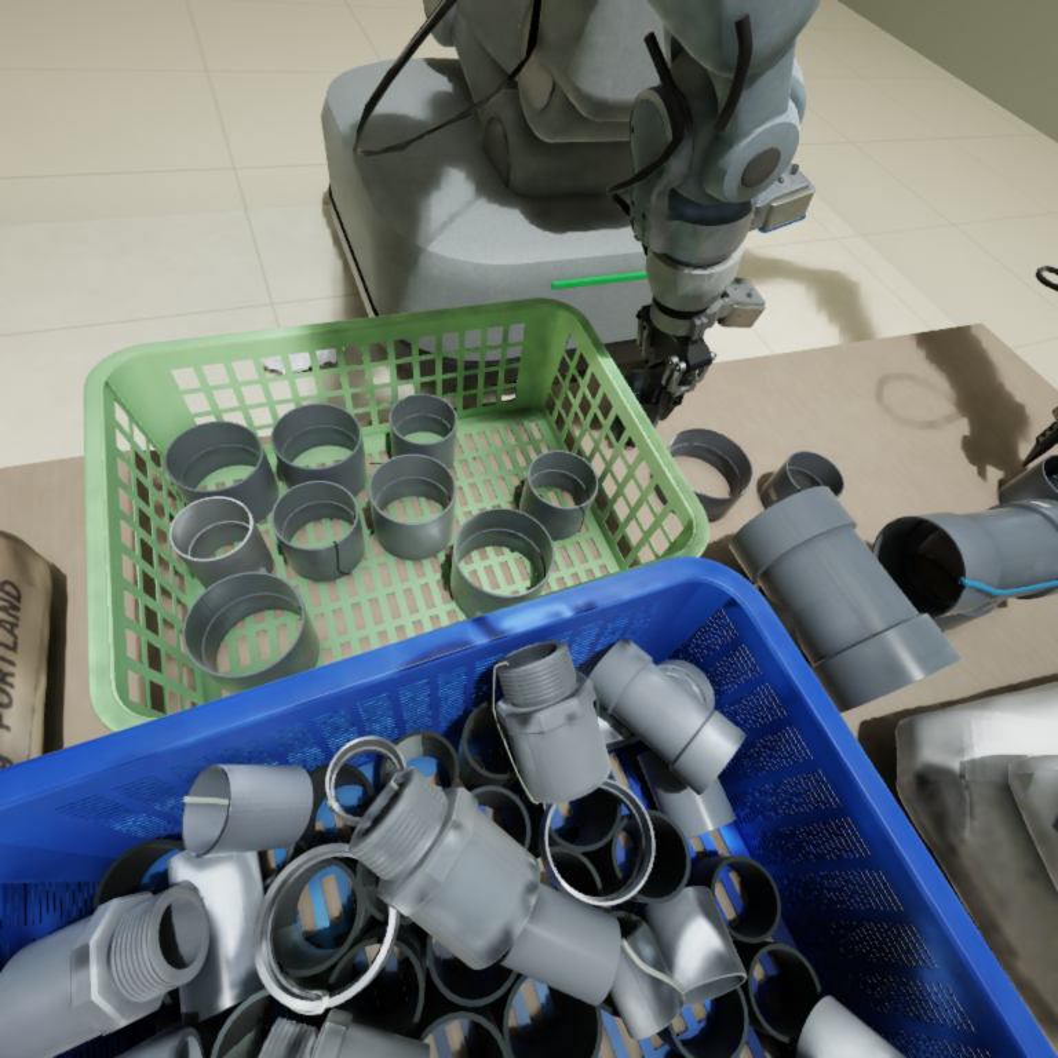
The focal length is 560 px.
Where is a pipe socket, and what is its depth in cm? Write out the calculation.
Position in the image: (584, 480)
Edges: (526, 480), (589, 508)
Apparent span = √((589 − 526)² + (508 − 480)²) = 69 px
Actual span ≈ 6.9 cm
Distance from the camera = focal length × actual span ÷ apparent span = 560 × 6.9 ÷ 69 = 56.0 cm
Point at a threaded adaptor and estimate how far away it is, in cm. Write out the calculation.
Position in the image: (54, 1002)
Edges: (73, 923), (124, 1026)
Apparent span = √((124 − 73)² + (1026 − 923)²) = 115 px
Actual span ≈ 5.8 cm
Distance from the camera = focal length × actual span ÷ apparent span = 560 × 5.8 ÷ 115 = 28.2 cm
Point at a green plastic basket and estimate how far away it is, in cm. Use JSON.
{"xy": [123, 378], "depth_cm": 47.2}
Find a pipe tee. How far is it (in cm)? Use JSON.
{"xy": [686, 726], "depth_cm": 39.8}
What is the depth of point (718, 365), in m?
0.81
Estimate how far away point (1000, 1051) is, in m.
0.31
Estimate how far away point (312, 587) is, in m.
0.54
